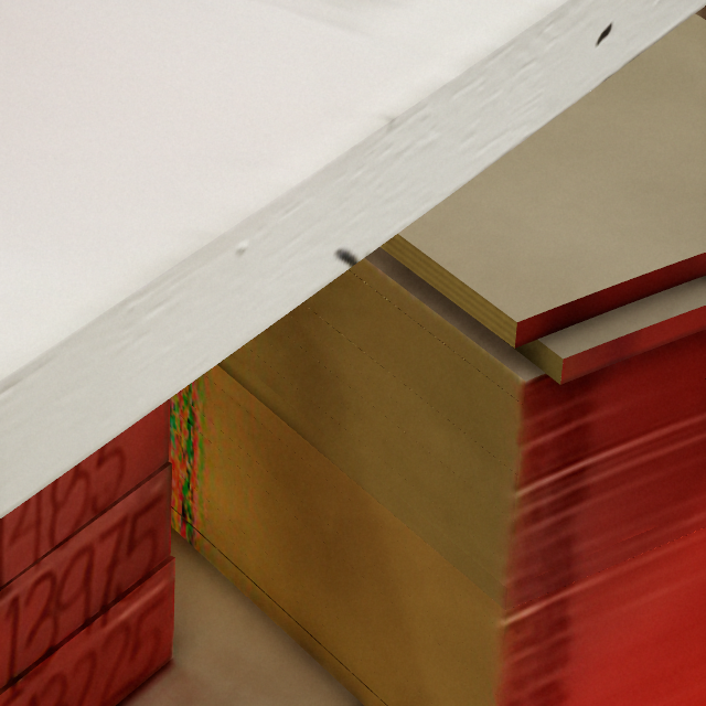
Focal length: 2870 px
Q1. Estimate how far from the lens point 600,635 is.
A1. About 80.9cm

Q2. Point 527,352 — depth?
A2. About 74.7cm

Q3. what depth is point 438,302 at
A3. About 77.0cm

Q4. I'd like the distance from the camera to point 139,556.
A4. About 83.5cm

